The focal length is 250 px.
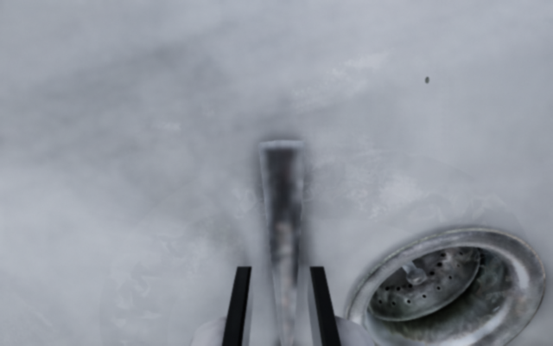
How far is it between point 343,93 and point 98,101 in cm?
9.1

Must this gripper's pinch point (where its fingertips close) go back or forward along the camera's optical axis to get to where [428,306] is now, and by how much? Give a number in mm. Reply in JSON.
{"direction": "forward", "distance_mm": 63}

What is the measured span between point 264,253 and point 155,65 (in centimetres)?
9.7

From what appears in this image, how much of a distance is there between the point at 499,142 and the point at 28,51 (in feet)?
0.55

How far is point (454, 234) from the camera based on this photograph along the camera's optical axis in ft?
0.42

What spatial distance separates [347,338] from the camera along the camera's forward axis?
9.1 cm

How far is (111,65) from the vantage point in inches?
3.10

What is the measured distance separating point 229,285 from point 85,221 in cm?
7.8

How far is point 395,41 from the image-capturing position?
0.295ft

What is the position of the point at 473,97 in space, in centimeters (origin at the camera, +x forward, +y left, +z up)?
(10.2, -8.0, 3.1)

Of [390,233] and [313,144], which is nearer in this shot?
[313,144]

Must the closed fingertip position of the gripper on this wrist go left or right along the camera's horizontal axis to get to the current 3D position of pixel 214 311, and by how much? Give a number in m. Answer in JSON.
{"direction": "left", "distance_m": 0.037}

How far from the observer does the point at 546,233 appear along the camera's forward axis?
5.16 inches

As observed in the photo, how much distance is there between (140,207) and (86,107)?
0.159 ft

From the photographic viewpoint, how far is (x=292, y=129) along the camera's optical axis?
0.11m

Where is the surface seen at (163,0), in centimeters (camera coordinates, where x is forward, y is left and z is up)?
(6.2, 2.7, 4.2)

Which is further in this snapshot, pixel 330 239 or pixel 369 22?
pixel 330 239

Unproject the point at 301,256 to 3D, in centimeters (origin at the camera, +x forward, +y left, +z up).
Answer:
(13.3, -1.3, -4.4)

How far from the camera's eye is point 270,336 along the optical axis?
154mm

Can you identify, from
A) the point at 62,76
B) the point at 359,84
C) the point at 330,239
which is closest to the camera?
the point at 62,76

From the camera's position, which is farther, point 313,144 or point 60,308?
point 60,308

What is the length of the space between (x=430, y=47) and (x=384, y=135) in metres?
0.04

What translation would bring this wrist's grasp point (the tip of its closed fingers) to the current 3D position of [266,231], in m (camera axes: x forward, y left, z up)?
(0.003, 0.007, 0.024)

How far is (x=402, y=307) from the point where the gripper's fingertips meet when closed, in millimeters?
123

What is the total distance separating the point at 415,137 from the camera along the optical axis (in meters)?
0.11

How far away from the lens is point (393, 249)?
13.7 centimetres

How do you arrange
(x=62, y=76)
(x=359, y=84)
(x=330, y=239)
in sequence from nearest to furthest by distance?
(x=62, y=76)
(x=359, y=84)
(x=330, y=239)
